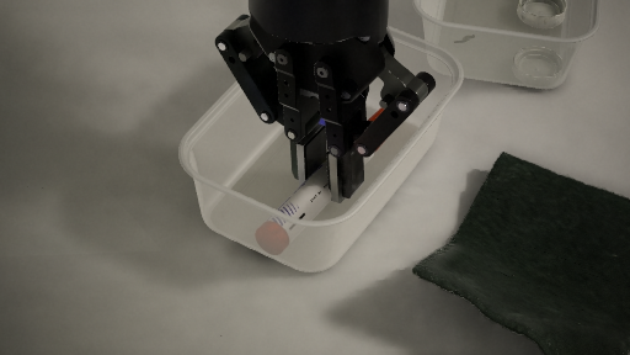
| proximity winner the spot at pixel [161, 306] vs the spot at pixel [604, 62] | The spot at pixel [161, 306]. |
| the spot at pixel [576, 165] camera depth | 91.0 cm. |
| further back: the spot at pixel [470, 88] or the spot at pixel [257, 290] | The spot at pixel [470, 88]. |
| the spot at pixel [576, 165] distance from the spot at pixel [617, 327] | 13.6 cm. |
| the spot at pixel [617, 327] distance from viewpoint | 80.5 cm. |
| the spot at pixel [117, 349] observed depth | 79.3 cm. |
